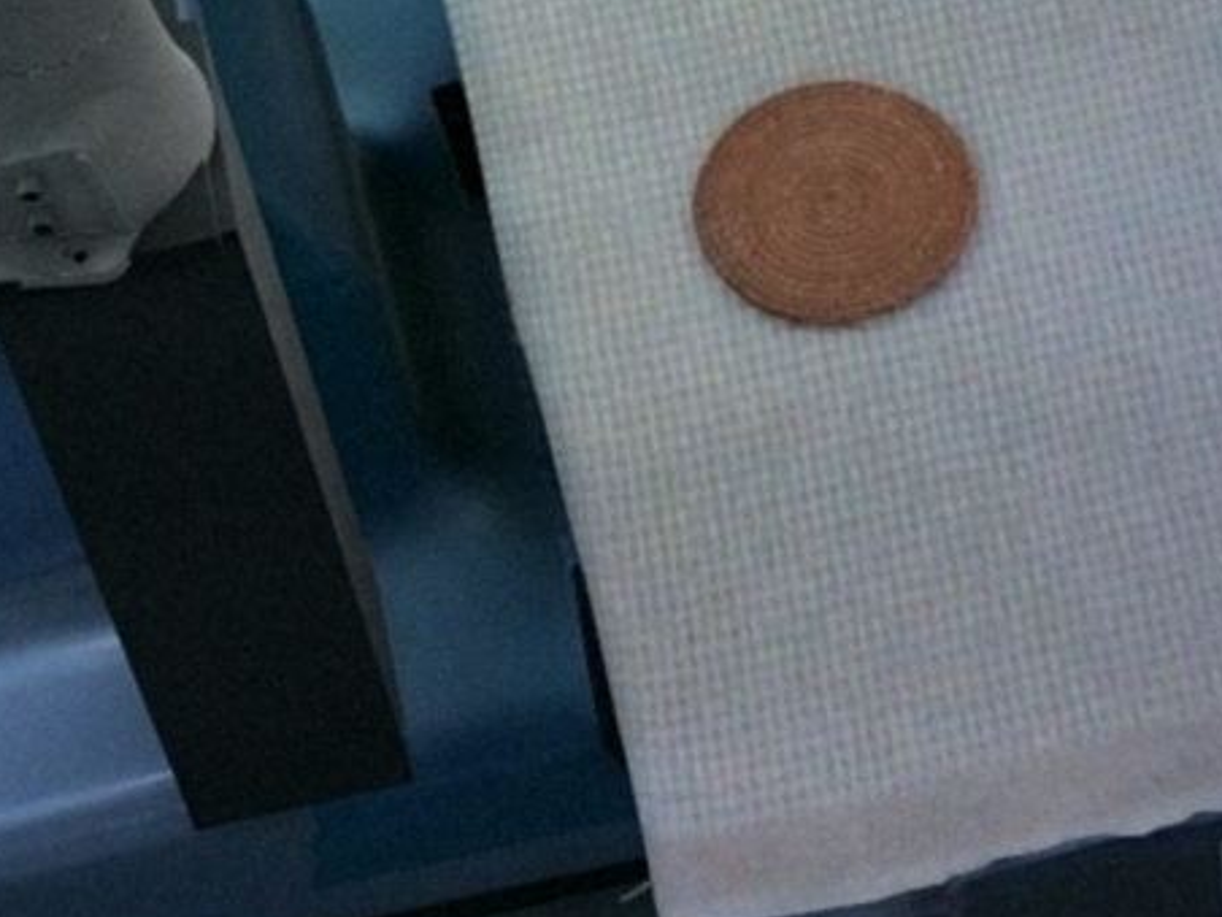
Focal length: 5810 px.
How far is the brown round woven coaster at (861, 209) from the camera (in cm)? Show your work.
Actual size: about 16.0 cm
Opposite edges: (692, 202), (978, 202)
Size in pixels = 978 - 692 = 286 px
Distance from the camera = focal length * actual size / size in pixels = 5810 * 16.0 / 286 = 325.0 cm
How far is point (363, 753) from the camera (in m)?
3.54
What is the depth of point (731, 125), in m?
3.27
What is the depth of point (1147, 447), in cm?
313.1
